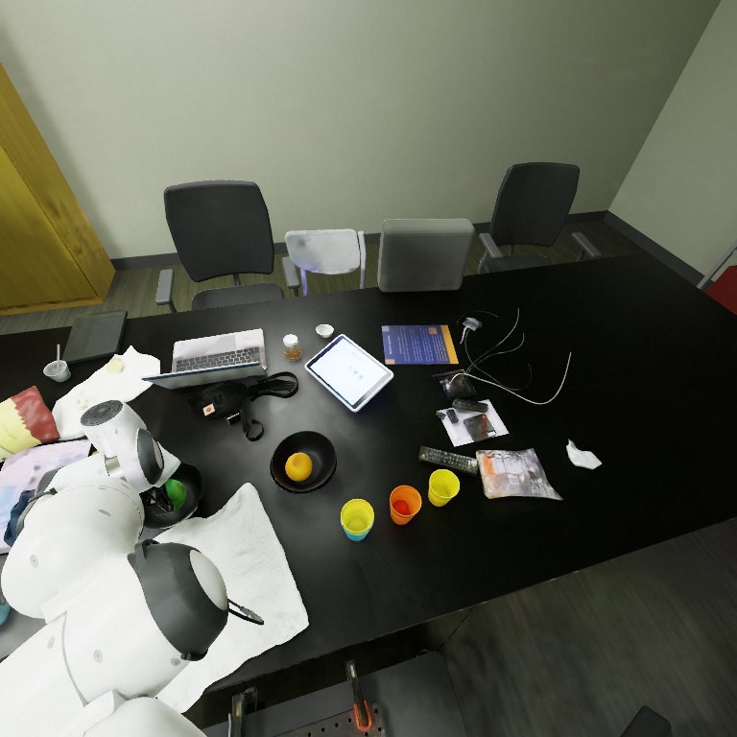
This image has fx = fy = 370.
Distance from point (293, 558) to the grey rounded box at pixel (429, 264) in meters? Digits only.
1.172
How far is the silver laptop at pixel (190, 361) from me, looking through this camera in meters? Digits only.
1.285
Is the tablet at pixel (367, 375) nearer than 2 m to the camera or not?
yes
